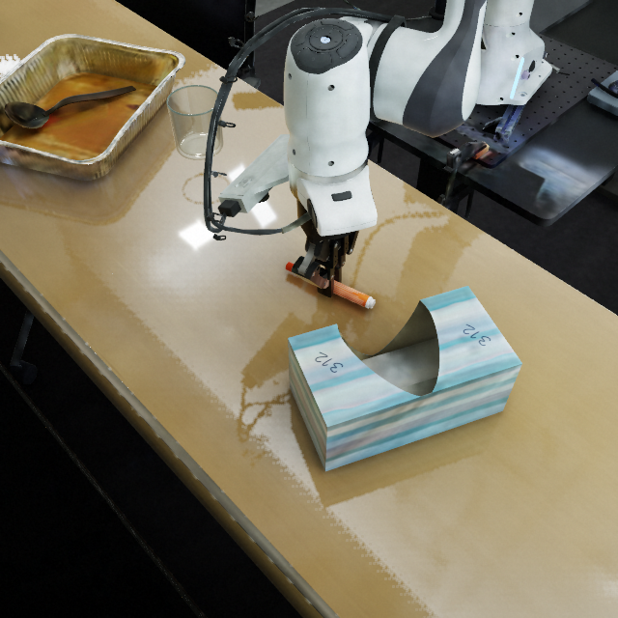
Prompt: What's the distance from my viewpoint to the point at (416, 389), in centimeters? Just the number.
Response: 80.4

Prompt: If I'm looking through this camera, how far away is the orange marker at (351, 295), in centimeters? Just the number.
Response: 89.6

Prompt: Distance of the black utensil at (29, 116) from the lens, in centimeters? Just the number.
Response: 115.9

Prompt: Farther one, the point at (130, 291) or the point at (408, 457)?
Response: point at (130, 291)

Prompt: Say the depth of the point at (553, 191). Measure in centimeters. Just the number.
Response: 116.4

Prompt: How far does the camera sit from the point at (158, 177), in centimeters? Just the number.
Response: 107.7

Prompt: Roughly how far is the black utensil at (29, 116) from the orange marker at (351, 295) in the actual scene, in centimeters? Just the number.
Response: 66.4

